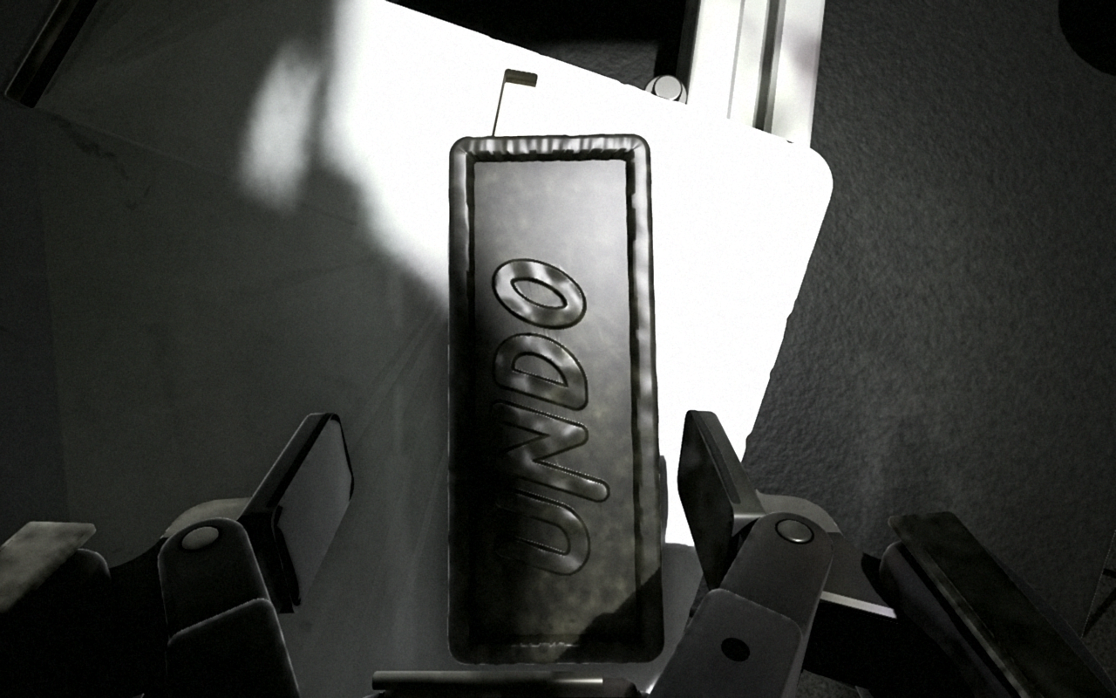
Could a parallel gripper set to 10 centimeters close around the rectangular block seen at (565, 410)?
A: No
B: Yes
B

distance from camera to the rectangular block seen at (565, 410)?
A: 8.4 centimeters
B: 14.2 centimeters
B

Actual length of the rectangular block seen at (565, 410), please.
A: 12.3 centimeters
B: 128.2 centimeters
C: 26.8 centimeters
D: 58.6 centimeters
A

